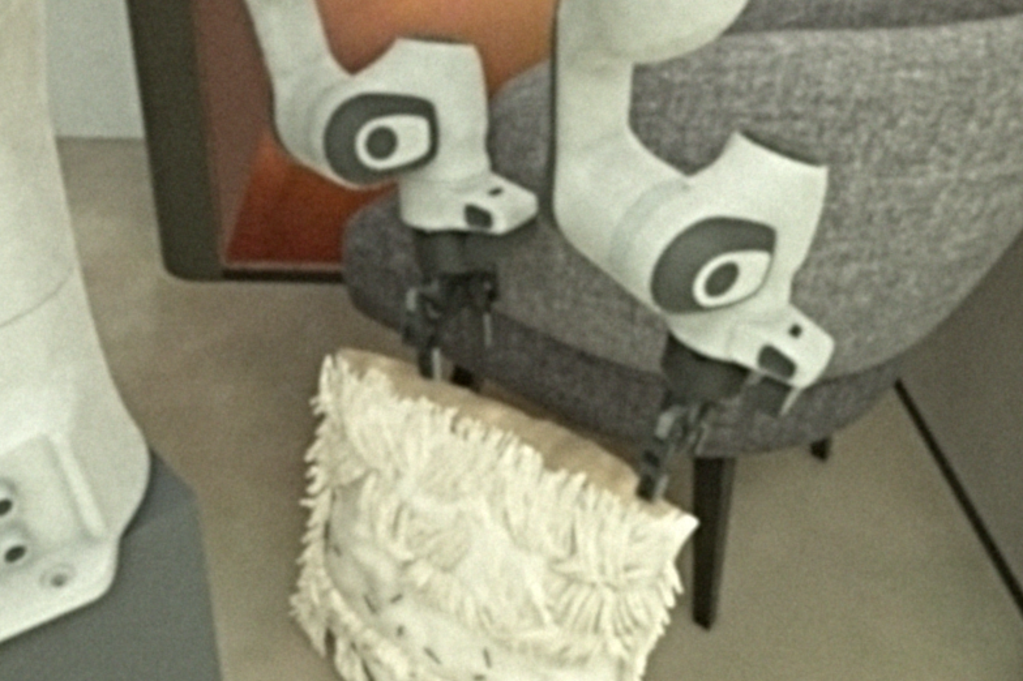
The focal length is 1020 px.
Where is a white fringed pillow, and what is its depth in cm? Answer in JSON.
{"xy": [437, 559], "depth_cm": 105.2}
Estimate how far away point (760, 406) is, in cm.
81.3
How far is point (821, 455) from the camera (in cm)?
158.3
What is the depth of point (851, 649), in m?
1.31
